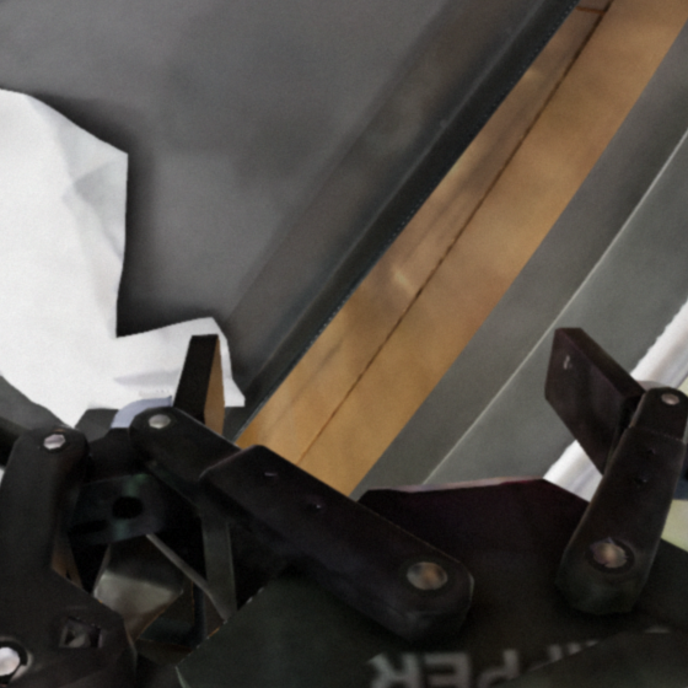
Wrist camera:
the white crumpled napkin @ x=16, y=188 relative to gripper (millimeters): 112 left, 37 up, 42 forward
TCP advance needed to reach pixel x=559, y=467 (millimeters): 70
side offset from the jaws to pixel x=559, y=467 (millimeters): 104 right
pixel x=559, y=467 vertical alignment error from the gripper axis, hand camera (millimeters): 100 down
TCP delta to pixel x=265, y=398 (millimeters): 33 left, 57 down, 68 forward
